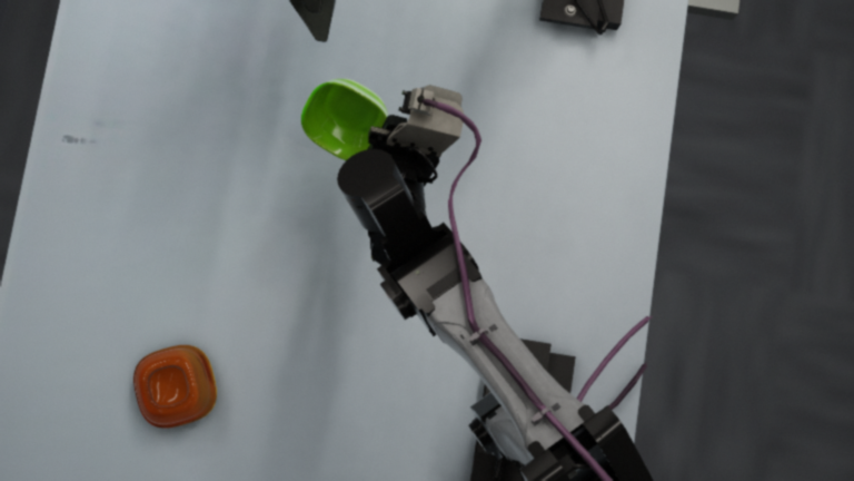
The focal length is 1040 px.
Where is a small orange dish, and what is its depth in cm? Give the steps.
Position in the image: (168, 395)
Edges: (136, 397), (213, 375)
Apparent span = √((213 − 136)² + (397 − 375)²) = 80 px
Physical span ≈ 9.4 cm
Distance from the camera = focal length × physical span ÷ apparent span = 1040 × 9.4 ÷ 80 = 122.2 cm
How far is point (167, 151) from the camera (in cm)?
133.1
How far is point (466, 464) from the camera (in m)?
1.29
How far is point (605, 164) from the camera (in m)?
1.35
